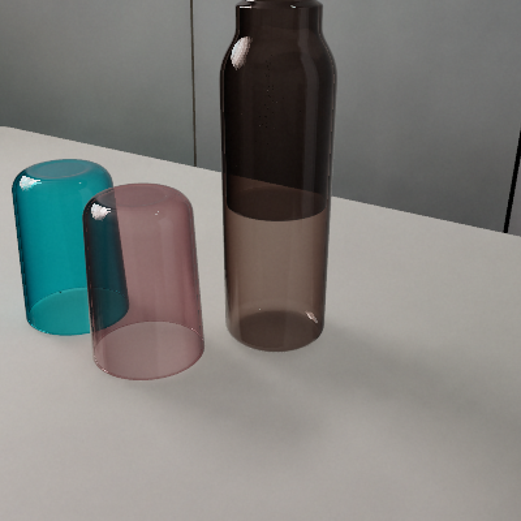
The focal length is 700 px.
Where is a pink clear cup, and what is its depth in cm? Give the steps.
Pixel: (162, 341)
Edge pixels: (136, 183), (150, 380)
Apparent span = sqrt((150 - 136)^2 + (380 - 183)^2) = 197 px
True span: about 11.4 cm
Depth = focal length * true span / apparent span = 700 * 11.4 / 197 = 40.5 cm
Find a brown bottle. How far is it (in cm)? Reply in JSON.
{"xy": [262, 81], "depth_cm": 35.8}
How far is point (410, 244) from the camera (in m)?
0.581
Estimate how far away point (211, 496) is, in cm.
32.3
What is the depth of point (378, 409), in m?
0.381
